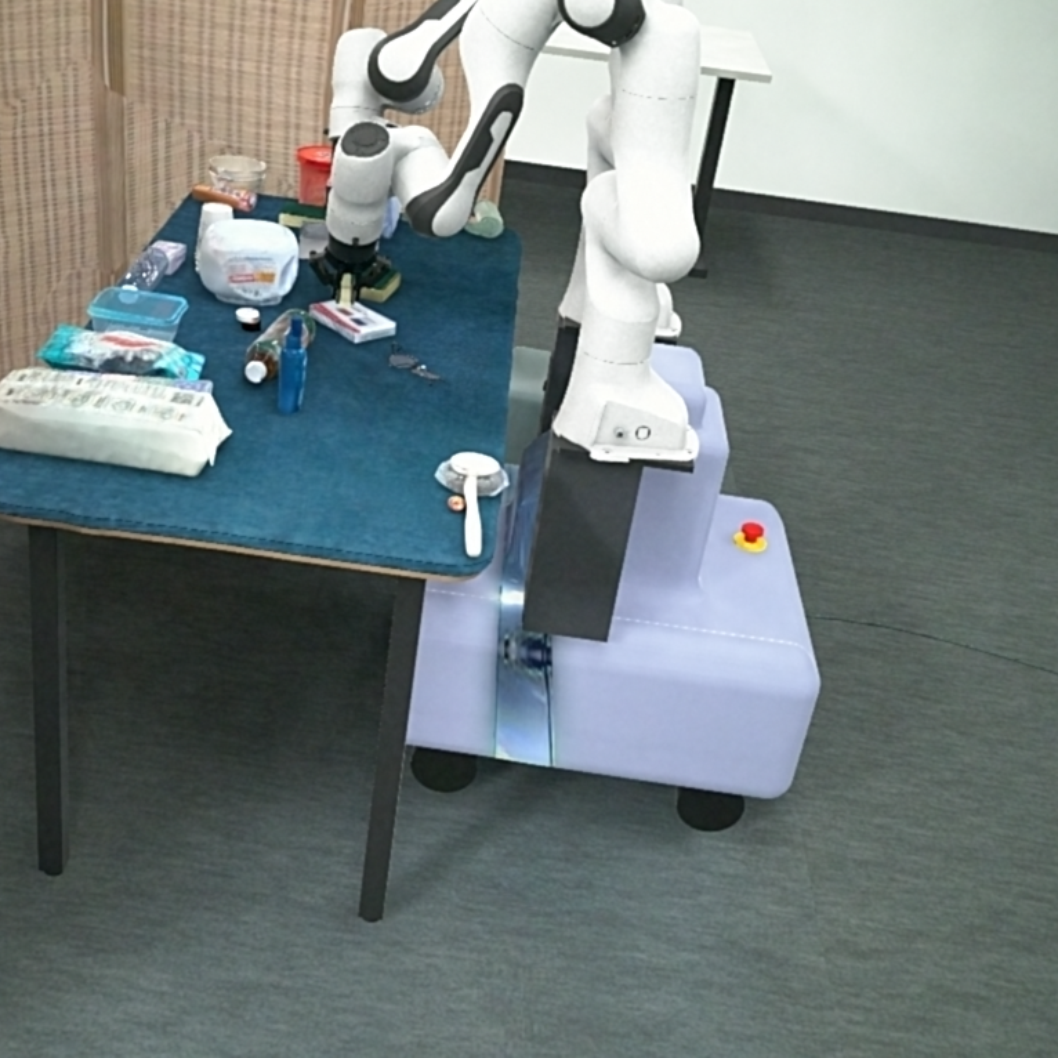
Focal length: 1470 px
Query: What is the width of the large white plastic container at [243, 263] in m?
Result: About 0.17 metres across.
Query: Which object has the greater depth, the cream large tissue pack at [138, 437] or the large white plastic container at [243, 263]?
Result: The farther one is the large white plastic container.
